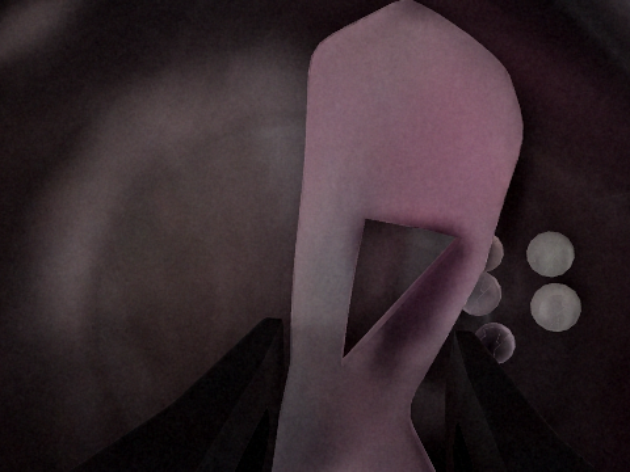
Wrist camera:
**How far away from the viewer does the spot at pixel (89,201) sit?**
130 mm

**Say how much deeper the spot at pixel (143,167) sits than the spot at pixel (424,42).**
33 mm

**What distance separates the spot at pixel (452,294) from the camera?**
106 mm

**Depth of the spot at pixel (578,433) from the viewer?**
114 mm

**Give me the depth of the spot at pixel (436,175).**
102 mm

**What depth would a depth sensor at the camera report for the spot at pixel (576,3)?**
83 mm

